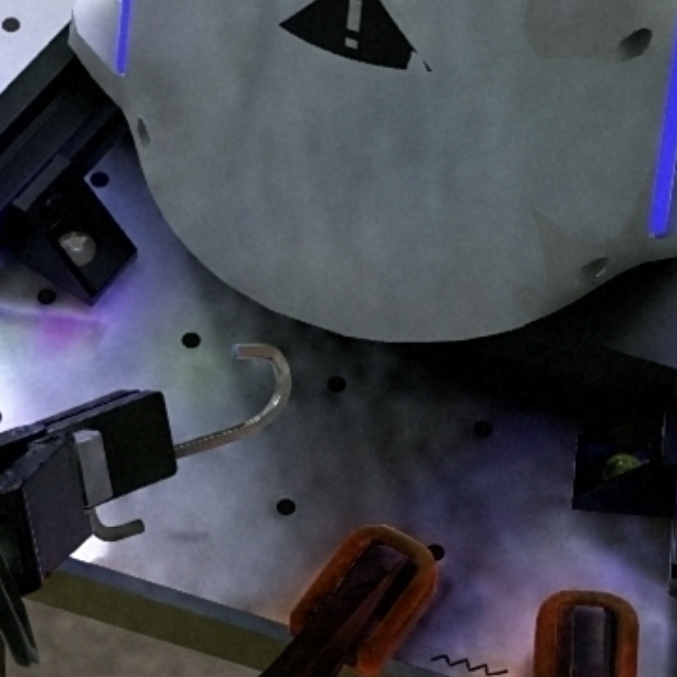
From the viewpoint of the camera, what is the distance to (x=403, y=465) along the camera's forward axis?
151.2 centimetres

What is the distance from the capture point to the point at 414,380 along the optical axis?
1526 mm

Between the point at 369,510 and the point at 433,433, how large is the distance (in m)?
0.029

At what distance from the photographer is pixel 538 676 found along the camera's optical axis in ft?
4.805

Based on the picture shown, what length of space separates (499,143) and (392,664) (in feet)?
0.454

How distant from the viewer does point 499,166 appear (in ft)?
4.764

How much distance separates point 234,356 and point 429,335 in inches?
2.03

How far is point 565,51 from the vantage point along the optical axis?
143.0 centimetres

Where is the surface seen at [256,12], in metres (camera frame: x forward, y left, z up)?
(1.431, 0.020, 0.080)

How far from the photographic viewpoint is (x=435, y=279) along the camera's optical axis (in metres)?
1.475

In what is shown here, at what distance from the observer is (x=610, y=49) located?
143.7cm

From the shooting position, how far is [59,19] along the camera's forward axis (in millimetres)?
1589

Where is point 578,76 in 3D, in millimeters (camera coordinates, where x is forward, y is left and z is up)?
(1438, -59, 65)

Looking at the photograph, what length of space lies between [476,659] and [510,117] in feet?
0.466
